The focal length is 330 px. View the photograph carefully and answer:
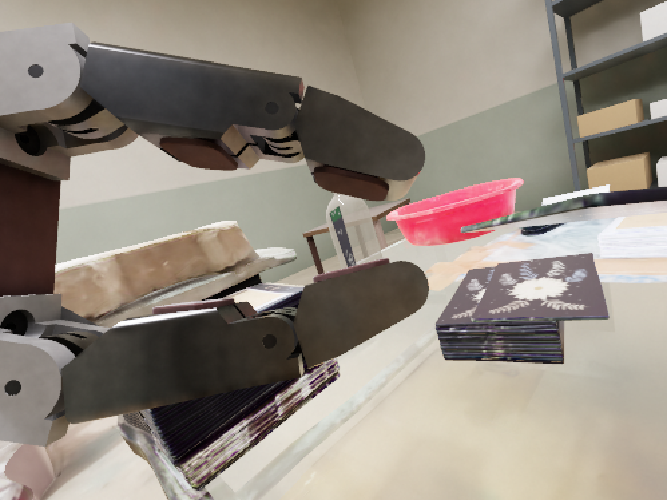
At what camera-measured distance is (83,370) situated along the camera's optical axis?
0.125 meters

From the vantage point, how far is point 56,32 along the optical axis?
13.7 centimetres

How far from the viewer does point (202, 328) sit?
12.3 centimetres

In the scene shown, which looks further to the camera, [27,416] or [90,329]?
[90,329]

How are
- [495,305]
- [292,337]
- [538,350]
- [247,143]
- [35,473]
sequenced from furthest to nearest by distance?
[35,473] > [495,305] > [538,350] > [247,143] > [292,337]

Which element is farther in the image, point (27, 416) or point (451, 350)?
point (451, 350)

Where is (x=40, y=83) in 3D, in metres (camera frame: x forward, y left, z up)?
(0.135, 0.098, 0.058)

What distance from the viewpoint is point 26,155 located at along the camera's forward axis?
151 millimetres

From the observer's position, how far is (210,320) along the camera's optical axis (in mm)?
123

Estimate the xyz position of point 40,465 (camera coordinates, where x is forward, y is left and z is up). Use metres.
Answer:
(1.217, 0.880, -0.676)

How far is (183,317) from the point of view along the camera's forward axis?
12.5 cm

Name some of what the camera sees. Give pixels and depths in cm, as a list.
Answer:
- paving stone [146,270]: 40.2 cm
- thin rectangular panel [634,198]: 7.3 cm
- red basin [476,201]: 75.0 cm

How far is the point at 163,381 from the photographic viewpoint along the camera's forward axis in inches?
4.84

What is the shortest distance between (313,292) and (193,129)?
0.241ft

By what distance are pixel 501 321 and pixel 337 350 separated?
248mm

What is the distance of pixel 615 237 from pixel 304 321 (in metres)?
0.557

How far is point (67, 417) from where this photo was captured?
12.4 centimetres

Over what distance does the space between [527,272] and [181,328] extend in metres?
0.397
